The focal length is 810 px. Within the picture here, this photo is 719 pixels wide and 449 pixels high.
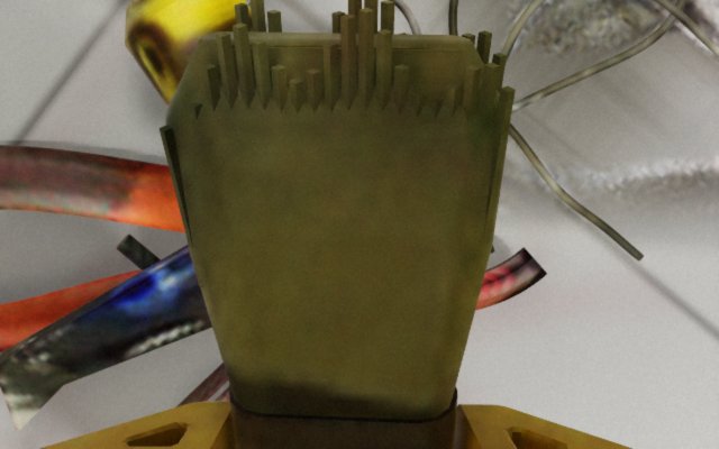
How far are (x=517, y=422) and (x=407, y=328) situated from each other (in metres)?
0.019

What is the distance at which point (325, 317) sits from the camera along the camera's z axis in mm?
77

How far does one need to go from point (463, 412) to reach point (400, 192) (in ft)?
0.105

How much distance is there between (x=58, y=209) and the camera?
239 millimetres

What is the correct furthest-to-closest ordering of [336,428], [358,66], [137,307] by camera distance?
[137,307]
[336,428]
[358,66]

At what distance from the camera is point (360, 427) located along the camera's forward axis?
0.282 ft

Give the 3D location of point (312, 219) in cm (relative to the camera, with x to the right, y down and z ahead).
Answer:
(-0.4, 0.0, 7.1)

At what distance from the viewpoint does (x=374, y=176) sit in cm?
6.9

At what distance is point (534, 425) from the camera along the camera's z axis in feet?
0.281

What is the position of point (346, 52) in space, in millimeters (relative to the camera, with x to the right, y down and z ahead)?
(-1, -14, 64)

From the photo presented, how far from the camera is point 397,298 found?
75 millimetres

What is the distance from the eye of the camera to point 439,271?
7.3cm

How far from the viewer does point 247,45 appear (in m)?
0.065

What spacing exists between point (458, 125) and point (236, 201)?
0.067 ft

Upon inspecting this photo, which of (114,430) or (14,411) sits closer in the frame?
(114,430)

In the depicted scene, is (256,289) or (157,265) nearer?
(256,289)
